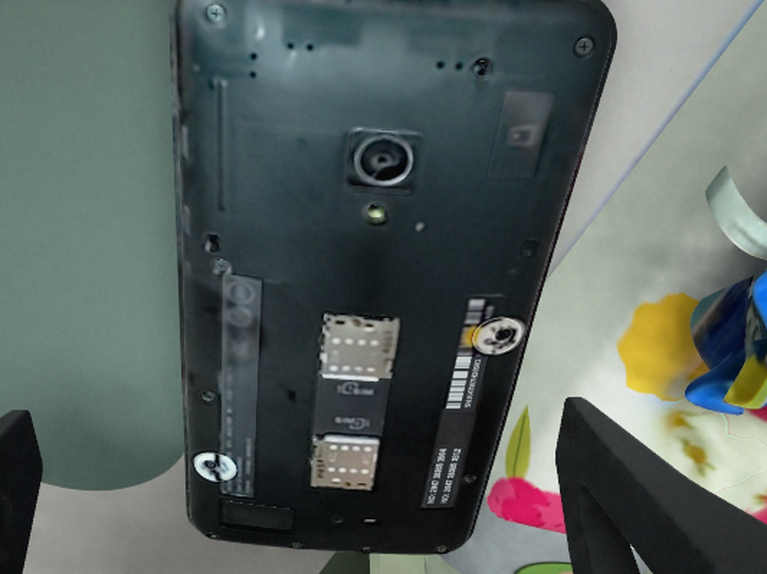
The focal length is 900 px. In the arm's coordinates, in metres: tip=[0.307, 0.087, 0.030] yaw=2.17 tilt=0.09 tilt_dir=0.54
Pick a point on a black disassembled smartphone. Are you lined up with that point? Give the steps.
Black disassembled smartphone: at (436, 146)
Going straight down, the gripper lands at: (302, 318)
Error right in the image ≈ 0.023 m
Error up in the image ≈ 0.039 m
Image right, in the arm's axes = (cos(yaw), sin(yaw)) = (cos(2.17), sin(2.17)) = (-0.564, 0.826)
Image up, in the arm's axes = (-sin(yaw), cos(yaw)) = (-0.826, -0.564)
Move = error right · image right + error up · image up = 0.023 · (-0.564, 0.826) + 0.039 · (-0.826, -0.564) = (-0.045, -0.003) m
New position = tip + move = (0.307, 0.087) + (-0.045, -0.003) = (0.262, 0.084) m
Length of the move = √((-0.045)² + (-0.003)²) = 0.045 m
Lined up (within 0.02 m)? 0.045 ≥ 0.02, so no
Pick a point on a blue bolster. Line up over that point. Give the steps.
Blue bolster: at (753, 367)
Going straight down, the gripper lands at: (302, 318)
Error right in the image ≈ 0.133 m
Error up in the image ≈ -0.076 m
Image right, in the arm's axes = (cos(yaw), sin(yaw)) = (cos(2.17), sin(2.17)) = (-0.564, 0.826)
Image up, in the arm's axes = (-sin(yaw), cos(yaw)) = (-0.826, -0.564)
Move = error right · image right + error up · image up = 0.133 · (-0.564, 0.826) + (-0.076) · (-0.826, -0.564) = (-0.012, 0.153) m
New position = tip + move = (0.307, 0.087) + (-0.012, 0.153) = (0.295, 0.240) m
Length of the move = √((-0.012)² + 0.153²) = 0.153 m
Lined up already (within 0.02 m)? 0.153 ≥ 0.02, so no
